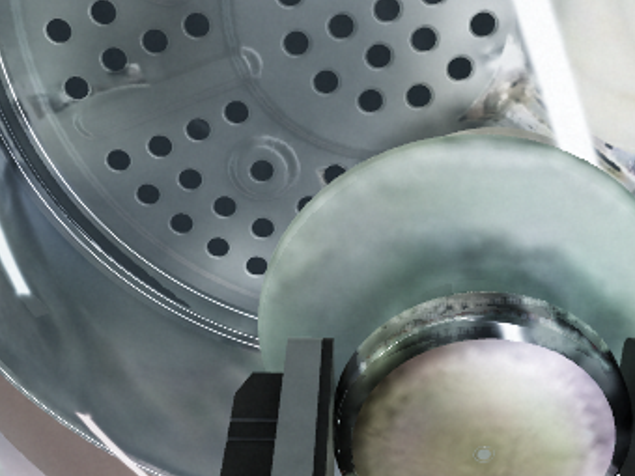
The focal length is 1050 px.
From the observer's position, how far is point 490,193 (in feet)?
0.518

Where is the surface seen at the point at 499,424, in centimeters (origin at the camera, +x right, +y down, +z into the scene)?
(2.5, 2.6, 14.4)

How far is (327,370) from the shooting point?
5.64 inches

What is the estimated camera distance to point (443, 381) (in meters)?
0.142

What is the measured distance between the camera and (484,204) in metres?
0.158

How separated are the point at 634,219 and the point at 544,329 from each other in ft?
0.104

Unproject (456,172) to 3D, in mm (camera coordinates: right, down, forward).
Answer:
(21, -10, 157)

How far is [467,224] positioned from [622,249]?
2.5cm

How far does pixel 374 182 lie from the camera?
0.521ft

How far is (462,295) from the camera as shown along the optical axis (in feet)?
0.470

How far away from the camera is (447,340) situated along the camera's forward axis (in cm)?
13.9

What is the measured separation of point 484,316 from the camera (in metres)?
0.139

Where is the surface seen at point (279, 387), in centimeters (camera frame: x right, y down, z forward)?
(-0.5, 2.1, 14.7)

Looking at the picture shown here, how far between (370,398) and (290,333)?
1.22 inches

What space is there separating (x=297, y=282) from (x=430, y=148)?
31mm

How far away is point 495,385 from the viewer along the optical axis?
141mm
